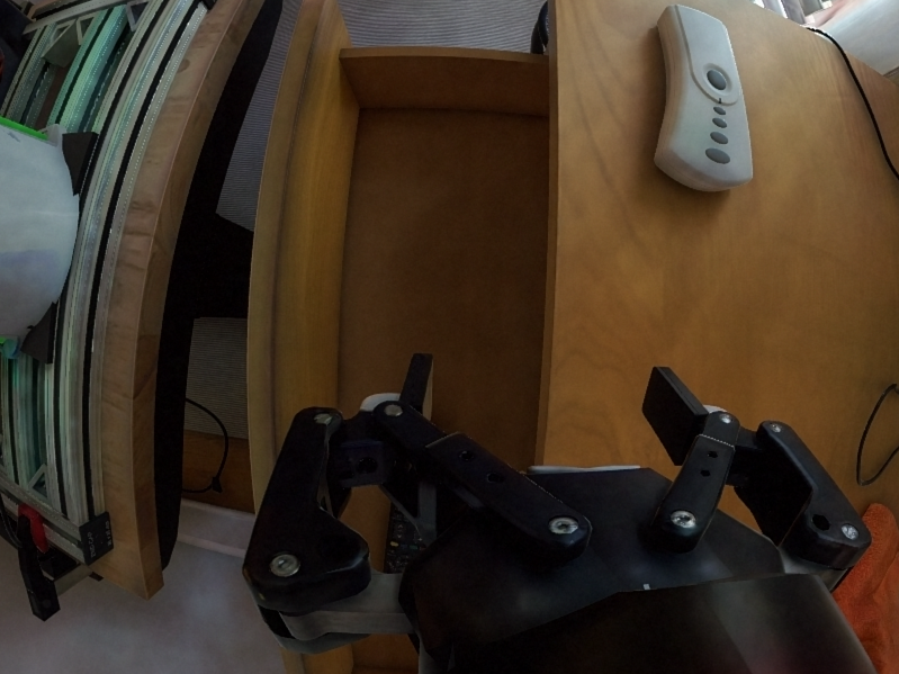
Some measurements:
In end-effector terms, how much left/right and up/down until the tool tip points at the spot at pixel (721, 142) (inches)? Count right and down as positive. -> 4.5, -4.1
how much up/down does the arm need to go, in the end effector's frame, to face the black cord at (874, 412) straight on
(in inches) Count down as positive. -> 2.2
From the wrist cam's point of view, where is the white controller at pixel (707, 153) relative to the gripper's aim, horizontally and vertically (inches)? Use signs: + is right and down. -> 4.0, -3.8
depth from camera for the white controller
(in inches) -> 7.7
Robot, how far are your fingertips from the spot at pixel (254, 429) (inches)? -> 8.2
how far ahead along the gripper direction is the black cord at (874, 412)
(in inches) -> 0.7
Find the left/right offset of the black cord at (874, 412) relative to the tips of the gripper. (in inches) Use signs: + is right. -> 10.6
